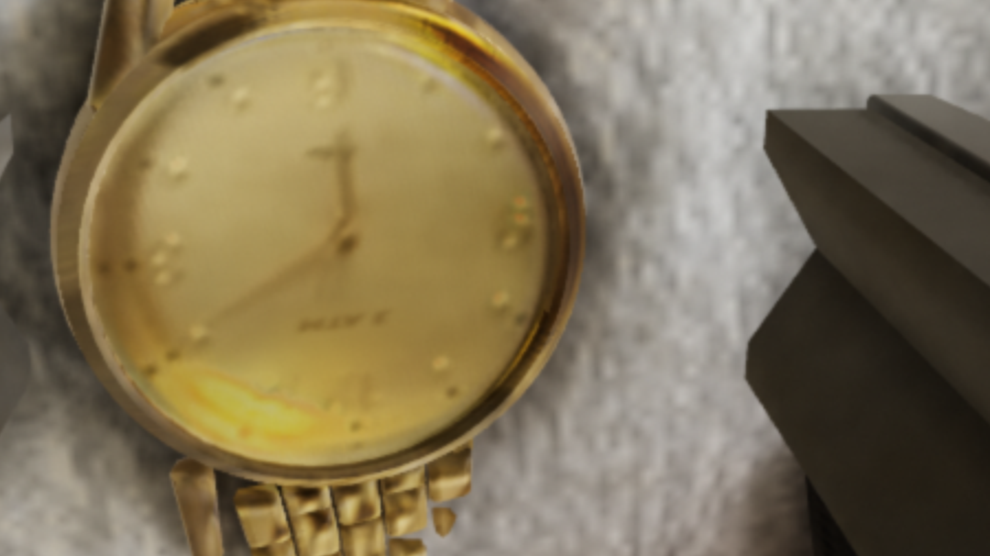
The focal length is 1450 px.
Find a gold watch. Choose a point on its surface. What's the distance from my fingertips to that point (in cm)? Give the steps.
Where the fingertips would meet: pixel (385, 232), depth ≈ 11.3 cm
Gold watch: pixel (348, 264), depth ≈ 11.1 cm
Forward = object depth - fingertip depth = 11.1 - 11.3 = -0.2 cm
Right of the fingertips ≈ -0.3 cm
Down from the fingertips ≈ 0.2 cm
Straight-line distance = sqrt(forward^2 + right^2 + down^2) = sqrt((-0.2)^2 + (-0.3)^2 + 0.2^2) = 0.4 cm
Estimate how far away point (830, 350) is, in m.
0.098
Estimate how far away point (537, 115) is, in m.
0.108
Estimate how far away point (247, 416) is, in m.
0.115
